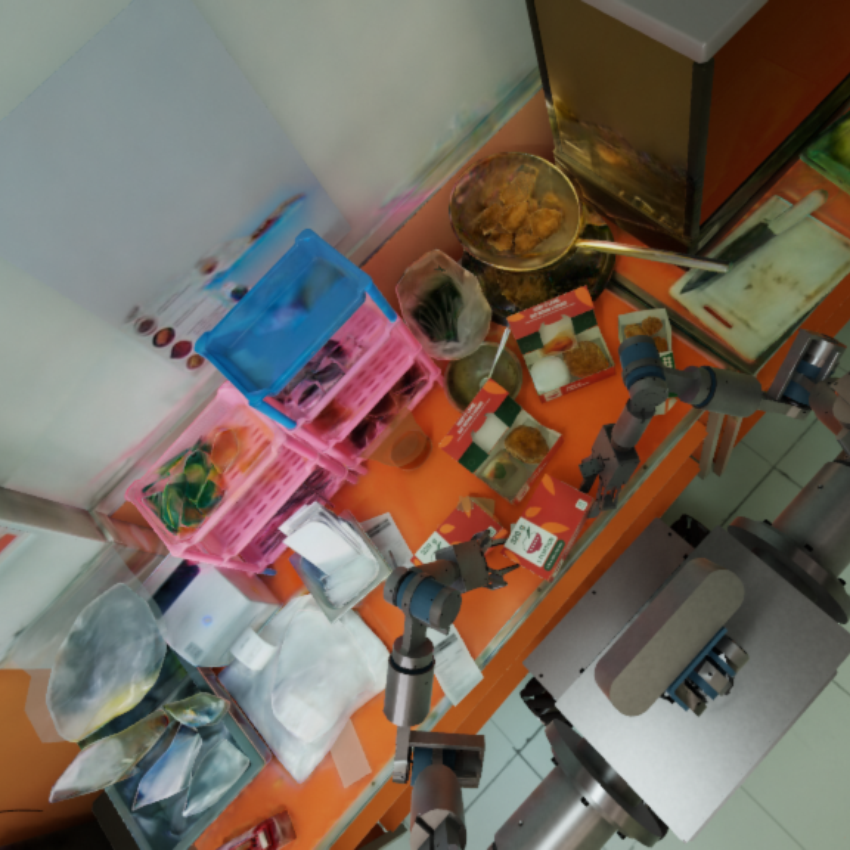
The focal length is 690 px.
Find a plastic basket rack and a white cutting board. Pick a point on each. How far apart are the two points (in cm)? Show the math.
Plastic basket rack: pixel (294, 304), depth ~ 126.8 cm
White cutting board: pixel (756, 306), depth ~ 149.2 cm
Offset in the image plane ~ 93.2 cm
Depth offset = 149.2 - 126.8 = 22.4 cm
Straight-line distance = sqrt(offset in the image plane**2 + depth offset**2) = sqrt(93.2**2 + 22.4**2) = 95.9 cm
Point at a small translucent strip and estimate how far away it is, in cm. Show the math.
Location: (344, 744)
Opposite edges: (339, 734), (358, 780)
Apparent size = sqrt((358 - 339)**2 + (780 - 734)**2) = 50 px
Physical size ~ 9.5 cm
Depth = focal length * physical size / apparent size = 690 * 9.5 / 50 = 131.1 cm
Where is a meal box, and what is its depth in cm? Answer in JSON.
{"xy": [555, 313], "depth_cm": 146.7}
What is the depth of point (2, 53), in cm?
85.9
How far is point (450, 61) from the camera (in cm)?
138.2
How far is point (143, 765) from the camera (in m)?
1.476
